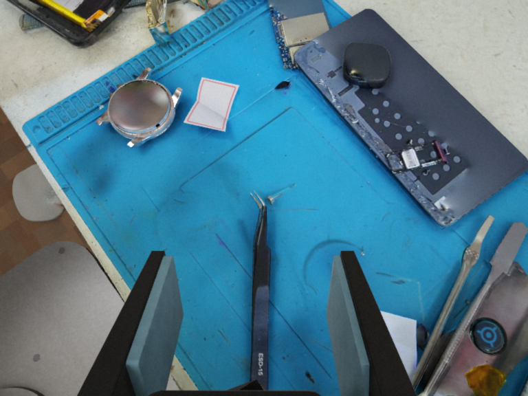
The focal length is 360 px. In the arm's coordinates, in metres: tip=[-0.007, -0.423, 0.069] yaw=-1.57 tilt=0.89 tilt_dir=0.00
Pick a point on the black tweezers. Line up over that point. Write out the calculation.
Black tweezers: pixel (261, 365)
Spot straight below the gripper: (257, 299)
Gap right in the picture ≈ 0.002 m
Gap up in the picture ≈ -0.034 m
Picture right, in the arm's axes = (cos(yaw), sin(yaw)) = (cos(-1.57), sin(-1.57)) = (0.001, -1.000)
Picture up, in the arm's axes = (-sin(yaw), cos(yaw)) = (1.000, 0.001)
Move = gap right × picture right + gap up × picture up = 0.002 × (0.001, -1.000) + (-0.034) × (1.000, 0.001) = (-0.034, -0.002) m
Target = tip + move = (-0.007, -0.423) + (-0.034, -0.002) = (-0.041, -0.425) m
Distance to move = √((-0.034)² + (-0.002)²) = 0.034 m
Lined up to begin with (within 0.02 m)? 0.034 ≥ 0.02, so no
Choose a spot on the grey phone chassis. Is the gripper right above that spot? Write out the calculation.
Grey phone chassis: pixel (469, 147)
Spot straight below the gripper: (257, 299)
Gap right in the picture ≈ 0.137 m
Gap up in the picture ≈ 0.096 m
Picture right, in the arm's axes = (cos(yaw), sin(yaw)) = (cos(-1.57), sin(-1.57)) = (0.001, -1.000)
Picture up, in the arm's axes = (-sin(yaw), cos(yaw)) = (1.000, 0.001)
Move = gap right × picture right + gap up × picture up = 0.137 × (0.001, -1.000) + 0.096 × (1.000, 0.001) = (0.096, -0.137) m
Target = tip + move = (-0.007, -0.423) + (0.096, -0.137) = (0.089, -0.560) m
Distance to move = √(0.096² + (-0.137)²) = 0.167 m
Lined up (within 0.02 m)? 0.167 ≥ 0.02, so no
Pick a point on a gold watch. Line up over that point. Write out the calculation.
Gold watch: pixel (162, 32)
Spot straight below the gripper: (257, 299)
Gap right in the picture ≈ -0.070 m
Gap up in the picture ≈ 0.184 m
Picture right, in the arm's axes = (cos(yaw), sin(yaw)) = (cos(-1.57), sin(-1.57)) = (0.001, -1.000)
Picture up, in the arm's axes = (-sin(yaw), cos(yaw)) = (1.000, 0.001)
Move = gap right × picture right + gap up × picture up = -0.070 × (0.001, -1.000) + 0.184 × (1.000, 0.001) = (0.184, 0.070) m
Target = tip + move = (-0.007, -0.423) + (0.184, 0.070) = (0.177, -0.353) m
Distance to move = √(0.184² + 0.070²) = 0.197 m
Lined up to begin with (within 0.02 m)? 0.197 ≥ 0.02, so no
